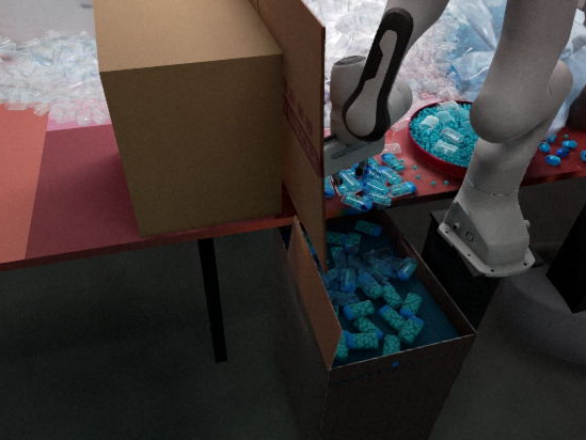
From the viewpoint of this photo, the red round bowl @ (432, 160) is 130.4 centimeters away.
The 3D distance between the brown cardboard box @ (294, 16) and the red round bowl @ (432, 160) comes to 63.8 centimeters.
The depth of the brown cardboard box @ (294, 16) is 80.4 centimeters.
